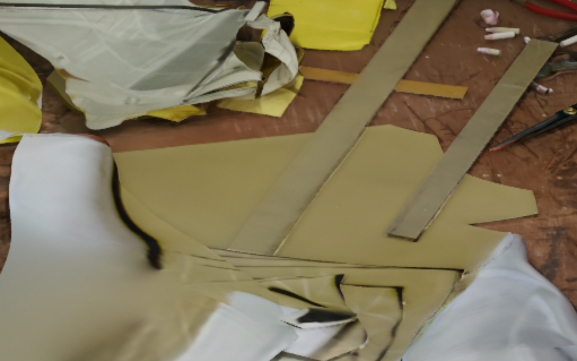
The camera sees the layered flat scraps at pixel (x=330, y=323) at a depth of 2.17 m.
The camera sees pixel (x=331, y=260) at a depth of 2.30 m.
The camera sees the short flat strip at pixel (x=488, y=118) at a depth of 2.53 m.
